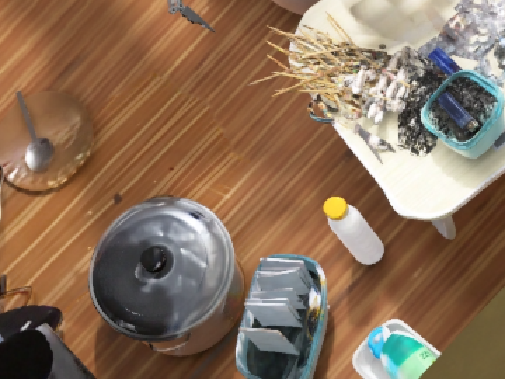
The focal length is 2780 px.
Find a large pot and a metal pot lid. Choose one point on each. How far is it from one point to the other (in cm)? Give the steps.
Large pot: at (220, 315), depth ≈ 442.9 cm
Metal pot lid: at (152, 268), depth ≈ 437.5 cm
Offset across the image ≈ 13.0 cm
Depth offset = 442.9 − 437.5 = 5.4 cm
Distance = √(offset across the image² + depth offset²) = √(13.0² + 5.4²) = 14.1 cm
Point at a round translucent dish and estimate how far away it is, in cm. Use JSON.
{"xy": [13, 138], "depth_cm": 473.3}
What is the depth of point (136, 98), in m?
4.71
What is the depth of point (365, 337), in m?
4.44
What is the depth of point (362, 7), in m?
4.35
